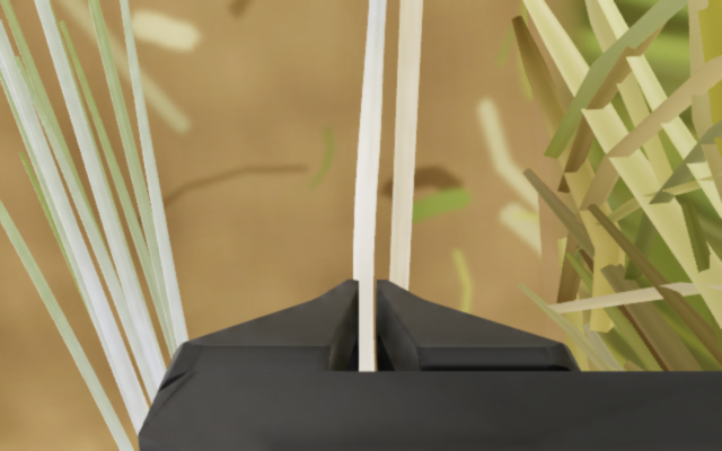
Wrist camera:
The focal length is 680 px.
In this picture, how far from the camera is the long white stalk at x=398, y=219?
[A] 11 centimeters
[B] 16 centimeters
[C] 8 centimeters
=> B
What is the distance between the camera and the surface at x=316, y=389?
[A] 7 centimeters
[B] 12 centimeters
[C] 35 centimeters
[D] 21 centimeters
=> A
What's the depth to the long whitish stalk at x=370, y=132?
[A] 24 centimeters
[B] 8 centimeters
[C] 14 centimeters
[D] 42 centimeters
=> C
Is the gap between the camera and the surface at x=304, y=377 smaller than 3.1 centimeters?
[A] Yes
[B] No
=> B
